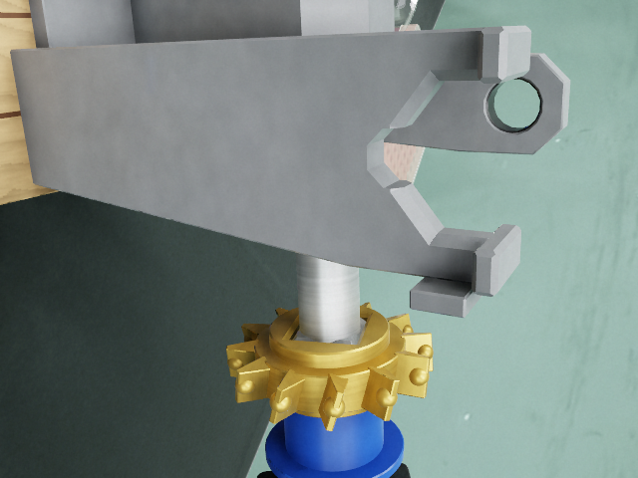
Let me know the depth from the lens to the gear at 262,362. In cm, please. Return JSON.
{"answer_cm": 14.3}
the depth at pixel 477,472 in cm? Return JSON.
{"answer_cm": 66.6}
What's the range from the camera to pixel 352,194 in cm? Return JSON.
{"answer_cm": 9.6}
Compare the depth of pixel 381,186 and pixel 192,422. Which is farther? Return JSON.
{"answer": "pixel 192,422"}
